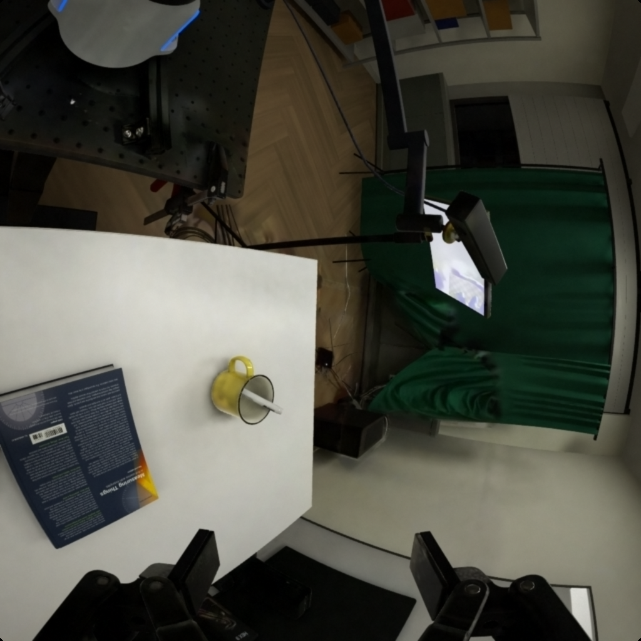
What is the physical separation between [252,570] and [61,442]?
34.37 inches

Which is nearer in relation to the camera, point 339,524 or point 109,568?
point 109,568

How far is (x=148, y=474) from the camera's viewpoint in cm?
39.9

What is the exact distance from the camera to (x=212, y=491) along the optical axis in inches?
22.34

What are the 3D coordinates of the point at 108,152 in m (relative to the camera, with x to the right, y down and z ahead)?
(-0.254, -0.201, 0.274)

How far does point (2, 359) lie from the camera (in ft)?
0.808

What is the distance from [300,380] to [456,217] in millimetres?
628

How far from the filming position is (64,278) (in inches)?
12.67

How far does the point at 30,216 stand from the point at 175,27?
2.336 feet

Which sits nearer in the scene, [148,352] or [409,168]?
[409,168]

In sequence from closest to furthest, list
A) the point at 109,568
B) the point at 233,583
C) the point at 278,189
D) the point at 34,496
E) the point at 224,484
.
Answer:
the point at 34,496, the point at 109,568, the point at 224,484, the point at 233,583, the point at 278,189

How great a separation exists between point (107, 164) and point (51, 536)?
51.8 cm

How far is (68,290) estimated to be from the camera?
0.328 meters

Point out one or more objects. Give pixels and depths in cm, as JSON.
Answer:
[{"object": "yellow mug", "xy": [251, 412], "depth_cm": 58.6}, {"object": "book", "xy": [46, 431], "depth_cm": 26.8}]

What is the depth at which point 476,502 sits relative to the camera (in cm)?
145.6

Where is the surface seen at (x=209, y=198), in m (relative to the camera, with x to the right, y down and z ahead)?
(-0.160, -0.175, 0.404)

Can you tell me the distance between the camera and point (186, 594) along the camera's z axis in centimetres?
7.0

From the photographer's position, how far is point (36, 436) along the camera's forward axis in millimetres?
255
